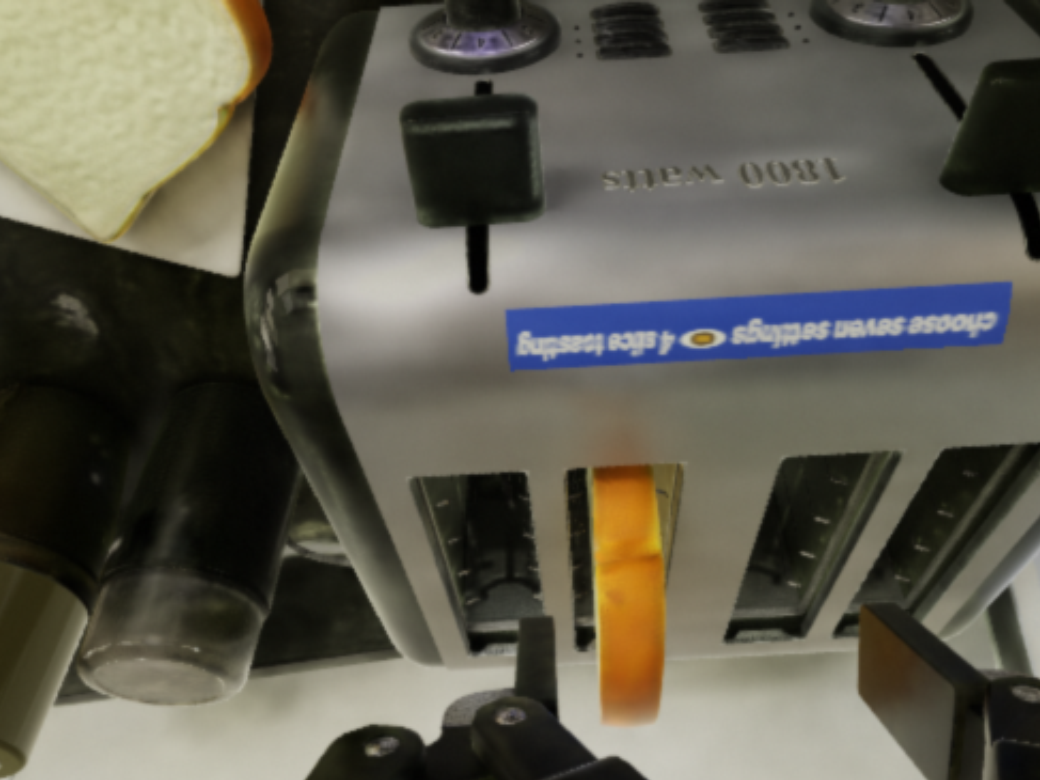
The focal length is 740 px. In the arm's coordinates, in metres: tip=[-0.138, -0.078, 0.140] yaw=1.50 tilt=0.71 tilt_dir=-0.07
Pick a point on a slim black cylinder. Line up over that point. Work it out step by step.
Slim black cylinder: at (212, 481)
Spot straight below the gripper: (663, 411)
Gap right in the image ≈ -0.217 m
Gap up in the image ≈ -0.171 m
Image right, in the arm's axes = (cos(yaw), sin(yaw)) = (cos(1.50), sin(1.50)) = (0.071, 0.997)
Image up, in the arm's axes = (-sin(yaw), cos(yaw)) = (-0.997, 0.071)
Move = gap right × image right + gap up × image up = -0.217 × (0.071, 0.997) + (-0.171) × (-0.997, 0.071) = (0.155, -0.228) m
New position = tip + move = (-0.138, -0.078) + (0.155, -0.228) = (0.017, -0.306) m
Distance to move = √(0.155² + (-0.228)²) = 0.276 m
Already lined up (within 0.02 m)? 0.276 ≥ 0.02, so no
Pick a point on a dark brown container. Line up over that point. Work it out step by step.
Dark brown container: at (16, 456)
Spot straight below the gripper: (663, 411)
Gap right in the image ≈ -0.325 m
Gap up in the image ≈ -0.158 m
Image right, in the arm's axes = (cos(yaw), sin(yaw)) = (cos(1.50), sin(1.50)) = (0.071, 0.997)
Image up, in the arm's axes = (-sin(yaw), cos(yaw)) = (-0.997, 0.071)
Move = gap right × image right + gap up × image up = -0.325 × (0.071, 0.997) + (-0.158) × (-0.997, 0.071) = (0.134, -0.335) m
New position = tip + move = (-0.138, -0.078) + (0.134, -0.335) = (-0.004, -0.413) m
Distance to move = √(0.134² + (-0.335)²) = 0.361 m
Already lined up (within 0.02 m)? 0.361 ≥ 0.02, so no
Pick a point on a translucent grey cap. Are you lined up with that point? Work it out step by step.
Translucent grey cap: at (195, 627)
Spot straight below the gripper: (663, 411)
Gap right in the image ≈ -0.209 m
Gap up in the image ≈ -0.179 m
Image right, in the arm's axes = (cos(yaw), sin(yaw)) = (cos(1.50), sin(1.50)) = (0.071, 0.997)
Image up, in the arm's axes = (-sin(yaw), cos(yaw)) = (-0.997, 0.071)
Move = gap right × image right + gap up × image up = -0.209 × (0.071, 0.997) + (-0.179) × (-0.997, 0.071) = (0.164, -0.221) m
New position = tip + move = (-0.138, -0.078) + (0.164, -0.221) = (0.026, -0.299) m
Distance to move = √(0.164² + (-0.221)²) = 0.275 m
Lined up (within 0.02 m)? 0.275 ≥ 0.02, so no
